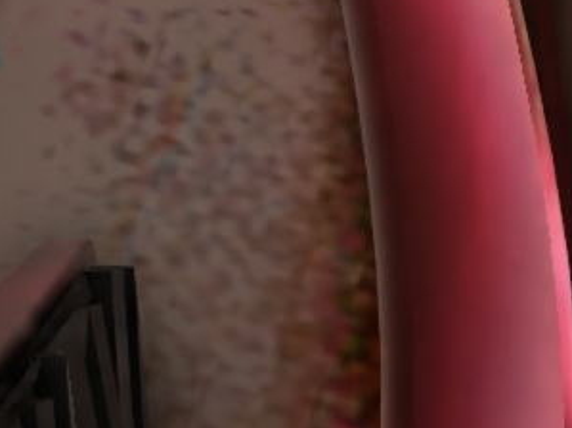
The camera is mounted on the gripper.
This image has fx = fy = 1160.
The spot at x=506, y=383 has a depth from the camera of eighty-four millimetres.
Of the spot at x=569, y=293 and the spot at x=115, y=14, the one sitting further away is the spot at x=115, y=14.
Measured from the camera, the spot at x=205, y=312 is one hundred five millimetres away.
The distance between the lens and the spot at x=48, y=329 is seventy millimetres.
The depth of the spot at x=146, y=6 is one hundred sixteen millimetres.
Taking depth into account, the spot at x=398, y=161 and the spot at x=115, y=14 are thirty-eight millimetres apart.
